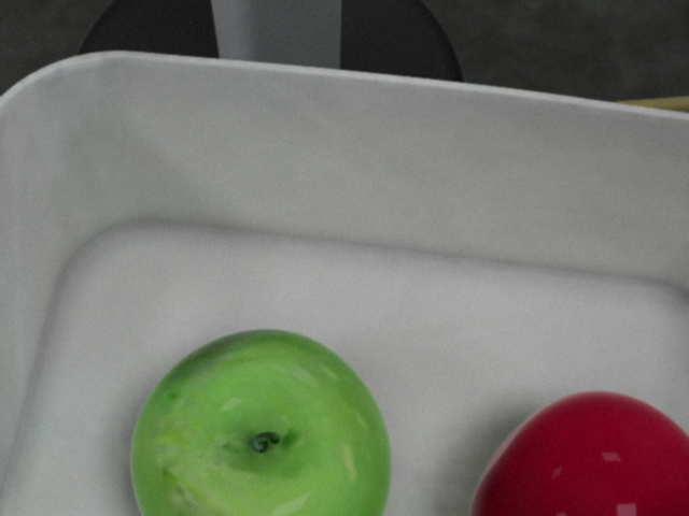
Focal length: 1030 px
the spot at pixel (48, 28) depth (from camera) - 56.4 in.
estimated 3D distance, the spot at pixel (208, 373) to the spot at pixel (33, 219) - 3.9 in.
depth at the spot at pixel (208, 373) - 12.1 in.
the spot at pixel (284, 228) distance to camera - 15.7 in.
distance camera to the spot at pixel (9, 52) - 55.6 in.
the spot at pixel (33, 219) z distance from camera - 14.2 in.
the spot at pixel (120, 392) depth (from camera) - 14.8 in.
distance from camera to the spot at pixel (417, 223) - 15.1 in.
